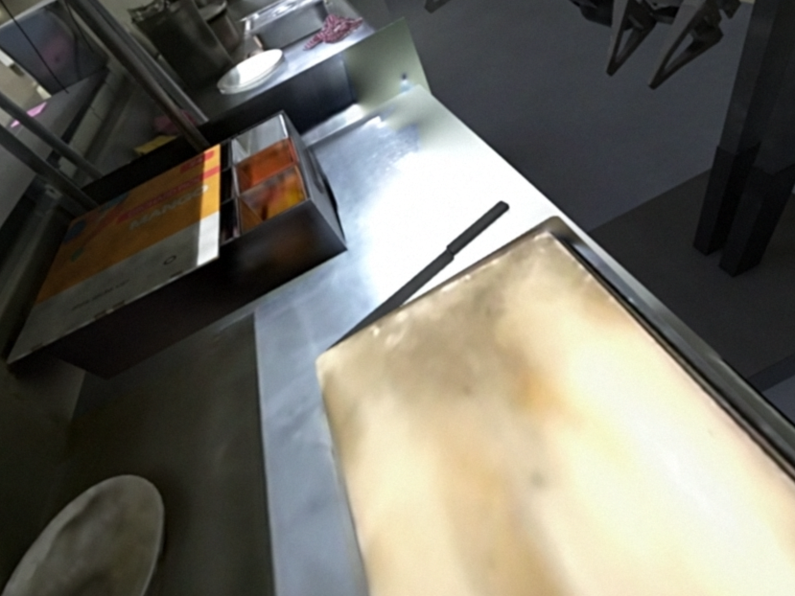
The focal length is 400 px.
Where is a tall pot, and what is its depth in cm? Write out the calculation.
Pixel: (174, 23)
Edges: (163, 58), (210, 28)
Size in the image = sqrt((210 - 163)**2 + (58 - 28)**2) = 56 px
True size ~ 18.4 cm
Distance from the camera = focal length * true size / size in the image = 400 * 18.4 / 56 = 131.4 cm
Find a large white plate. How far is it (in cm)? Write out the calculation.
Pixel: (243, 70)
Edges: (217, 86), (282, 54)
Size in the image = sqrt((282 - 217)**2 + (86 - 54)**2) = 72 px
True size ~ 22.4 cm
Distance from the camera = focal length * true size / size in the image = 400 * 22.4 / 72 = 124.4 cm
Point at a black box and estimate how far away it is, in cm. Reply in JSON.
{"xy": [110, 333], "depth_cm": 54.5}
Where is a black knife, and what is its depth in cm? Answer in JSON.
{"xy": [450, 255], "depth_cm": 52.9}
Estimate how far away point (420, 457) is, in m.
0.34
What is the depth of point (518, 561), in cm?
28.0
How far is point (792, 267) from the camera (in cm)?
105.8
